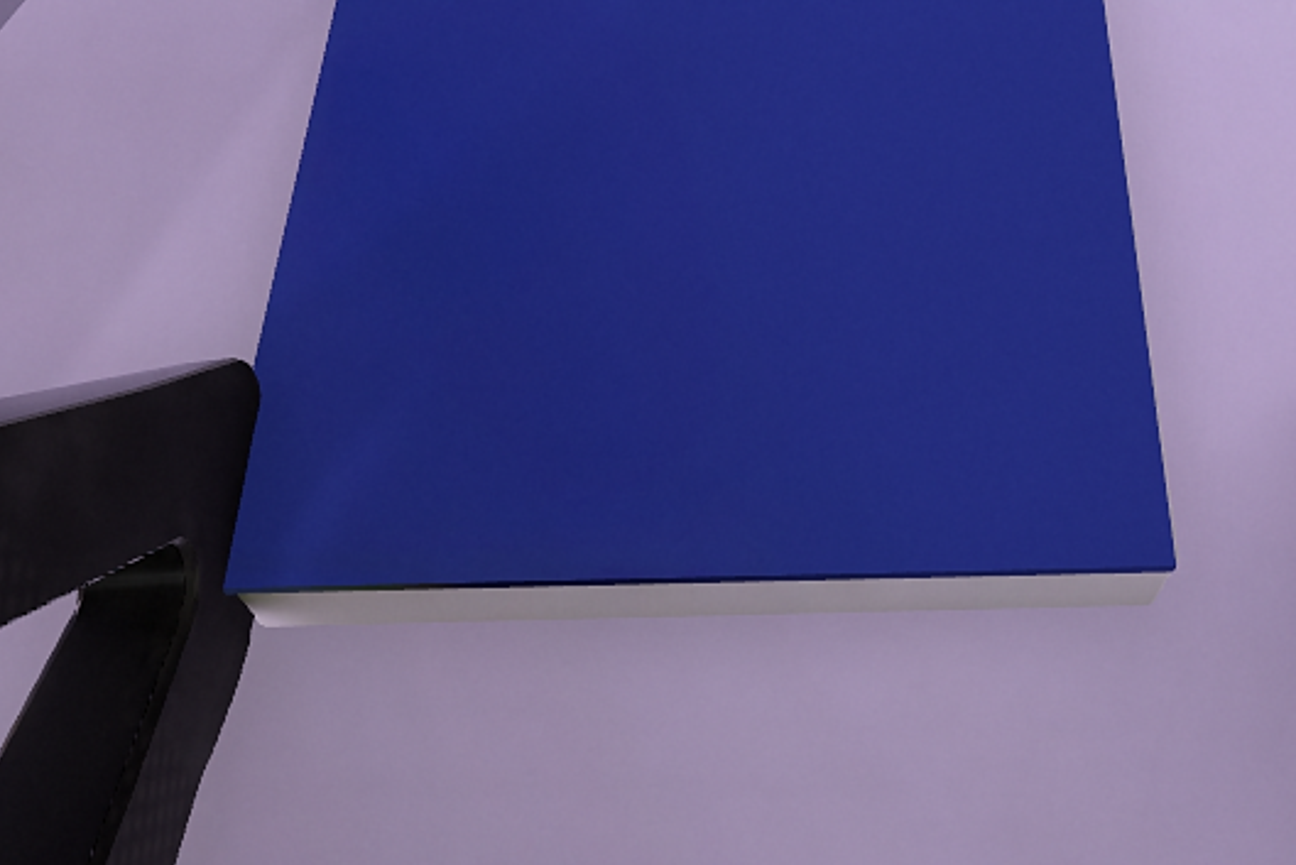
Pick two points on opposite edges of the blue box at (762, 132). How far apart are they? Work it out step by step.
Real span ~ 6.2 cm
Edge pixels: (304, 144), (1122, 124)
Apparent span = sqrt((1122 - 304)**2 + (144 - 124)**2) = 818 px
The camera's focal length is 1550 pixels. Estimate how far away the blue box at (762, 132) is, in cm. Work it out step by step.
Depth = focal length * real span / apparent span = 1550 * 6.2 / 818 = 11.7 cm
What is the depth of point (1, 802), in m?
0.085
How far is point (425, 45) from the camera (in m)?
0.122
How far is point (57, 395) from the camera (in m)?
0.085
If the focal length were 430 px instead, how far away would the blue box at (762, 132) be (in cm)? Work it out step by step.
Depth = focal length * real span / apparent span = 430 * 6.2 / 818 = 3.3 cm
